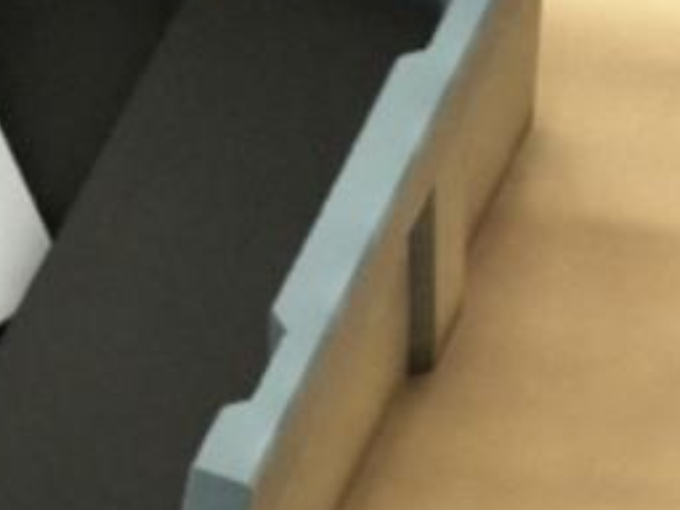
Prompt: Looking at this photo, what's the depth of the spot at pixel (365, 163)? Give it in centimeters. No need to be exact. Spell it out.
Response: One hundred seventy-five centimetres.

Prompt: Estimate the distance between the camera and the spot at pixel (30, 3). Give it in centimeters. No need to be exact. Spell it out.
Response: One hundred ninety-eight centimetres.

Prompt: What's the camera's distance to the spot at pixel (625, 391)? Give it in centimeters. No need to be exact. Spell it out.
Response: One hundred ninety centimetres.

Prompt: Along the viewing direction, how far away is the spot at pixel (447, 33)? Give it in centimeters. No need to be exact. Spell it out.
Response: One hundred seventy-seven centimetres.

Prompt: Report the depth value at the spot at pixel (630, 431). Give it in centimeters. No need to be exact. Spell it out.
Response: One hundred eighty-nine centimetres.

